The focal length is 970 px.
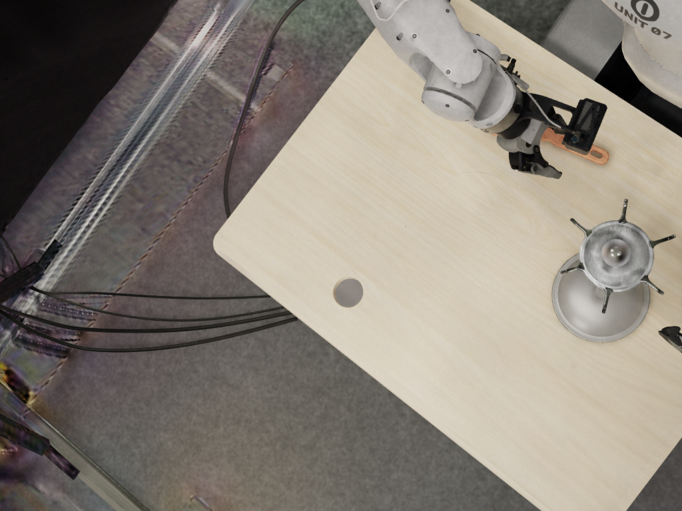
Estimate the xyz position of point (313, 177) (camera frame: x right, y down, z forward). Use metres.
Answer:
(-0.047, -0.134, 1.672)

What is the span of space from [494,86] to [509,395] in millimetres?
513

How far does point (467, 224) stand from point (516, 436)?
350mm

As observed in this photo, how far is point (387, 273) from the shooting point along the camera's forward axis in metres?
1.616

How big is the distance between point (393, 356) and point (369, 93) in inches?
17.85

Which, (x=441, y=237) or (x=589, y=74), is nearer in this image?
(x=441, y=237)

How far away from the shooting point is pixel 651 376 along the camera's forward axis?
4.918ft

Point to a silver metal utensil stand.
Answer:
(617, 261)

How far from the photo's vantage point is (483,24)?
1652mm

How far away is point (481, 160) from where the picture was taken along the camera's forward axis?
161.3 centimetres

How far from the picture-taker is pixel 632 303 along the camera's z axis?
1512 millimetres

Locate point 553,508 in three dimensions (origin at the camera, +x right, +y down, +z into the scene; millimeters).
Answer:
(327, 389, 1498)

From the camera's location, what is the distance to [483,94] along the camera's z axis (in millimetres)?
1251

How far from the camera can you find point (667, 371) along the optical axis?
1.495m

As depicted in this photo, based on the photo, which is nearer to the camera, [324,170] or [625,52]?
[625,52]

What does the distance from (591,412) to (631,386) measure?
0.073 m

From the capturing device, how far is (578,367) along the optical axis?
1525mm

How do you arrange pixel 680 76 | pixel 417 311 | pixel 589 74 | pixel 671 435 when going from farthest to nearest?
pixel 589 74
pixel 417 311
pixel 671 435
pixel 680 76
